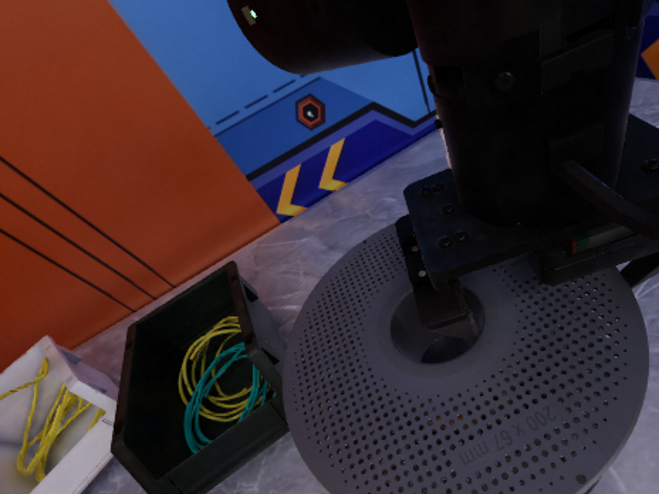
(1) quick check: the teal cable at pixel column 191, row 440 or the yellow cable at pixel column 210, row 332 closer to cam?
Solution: The teal cable
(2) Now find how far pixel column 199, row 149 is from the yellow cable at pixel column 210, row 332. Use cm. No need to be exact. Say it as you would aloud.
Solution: Twenty-eight centimetres
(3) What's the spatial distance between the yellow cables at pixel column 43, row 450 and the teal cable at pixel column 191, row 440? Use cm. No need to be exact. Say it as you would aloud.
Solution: Sixteen centimetres
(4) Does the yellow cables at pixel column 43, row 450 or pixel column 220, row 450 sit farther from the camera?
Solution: The yellow cables at pixel column 43, row 450
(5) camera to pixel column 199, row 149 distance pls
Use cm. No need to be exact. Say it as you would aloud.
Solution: Fifty-one centimetres
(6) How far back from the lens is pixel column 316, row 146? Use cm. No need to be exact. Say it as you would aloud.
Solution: Fifty-four centimetres
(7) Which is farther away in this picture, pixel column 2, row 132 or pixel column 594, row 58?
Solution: Pixel column 2, row 132
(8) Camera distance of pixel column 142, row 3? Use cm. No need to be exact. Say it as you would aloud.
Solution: Forty-three centimetres
